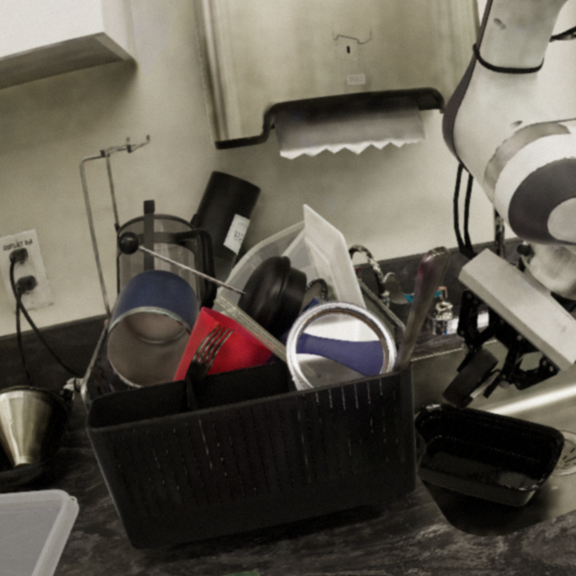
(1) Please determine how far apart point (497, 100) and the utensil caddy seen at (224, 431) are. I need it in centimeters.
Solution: about 35.6cm
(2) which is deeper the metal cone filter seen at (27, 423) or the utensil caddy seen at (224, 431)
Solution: the metal cone filter
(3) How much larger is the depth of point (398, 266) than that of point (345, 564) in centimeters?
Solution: about 45.7cm
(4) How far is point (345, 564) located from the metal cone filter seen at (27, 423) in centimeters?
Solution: about 41.9cm
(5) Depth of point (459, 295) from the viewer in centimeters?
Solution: about 95.6cm
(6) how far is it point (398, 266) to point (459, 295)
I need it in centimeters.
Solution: about 12.0cm
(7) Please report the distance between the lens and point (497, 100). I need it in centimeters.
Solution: about 48.1cm
